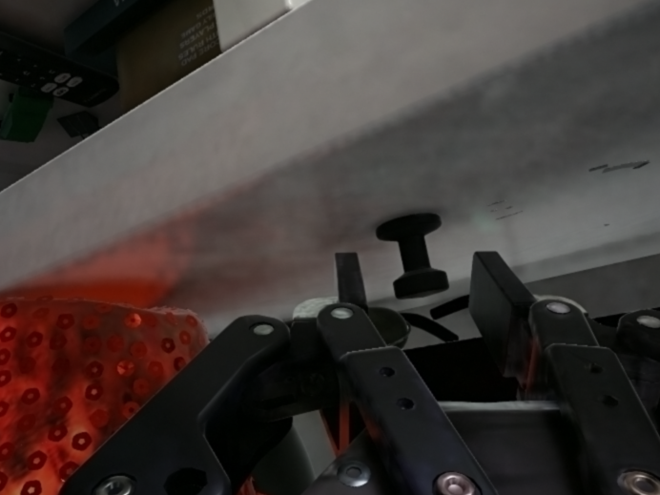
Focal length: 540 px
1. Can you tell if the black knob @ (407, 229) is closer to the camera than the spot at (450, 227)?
Yes.
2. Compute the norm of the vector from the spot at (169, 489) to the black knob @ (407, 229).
9.7 centimetres.
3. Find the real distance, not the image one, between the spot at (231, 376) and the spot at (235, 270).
9.2 centimetres.
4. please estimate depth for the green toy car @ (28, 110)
41.6 centimetres.
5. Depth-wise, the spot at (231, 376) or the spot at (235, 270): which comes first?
The spot at (231, 376).
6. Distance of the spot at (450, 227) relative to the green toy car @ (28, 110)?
37.1 centimetres.
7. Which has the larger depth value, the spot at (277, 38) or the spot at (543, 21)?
The spot at (277, 38).
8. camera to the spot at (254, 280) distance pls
22.2 centimetres.
